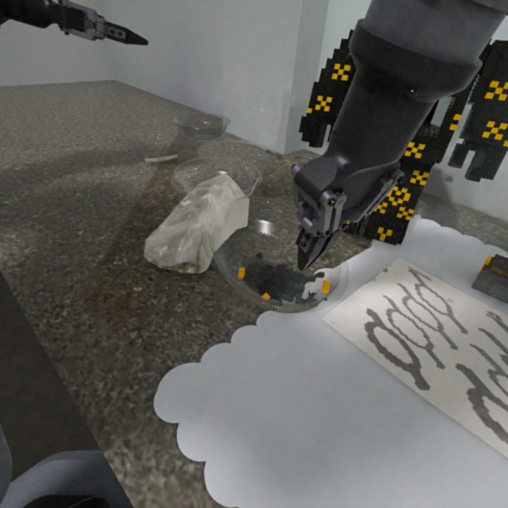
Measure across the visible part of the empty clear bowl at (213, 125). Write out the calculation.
True size: about 13.6 cm
Edges: (177, 127), (226, 127)
Size in the image = 226 - 177 = 49 px
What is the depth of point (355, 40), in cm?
16.3
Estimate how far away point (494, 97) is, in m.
0.380
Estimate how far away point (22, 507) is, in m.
0.569
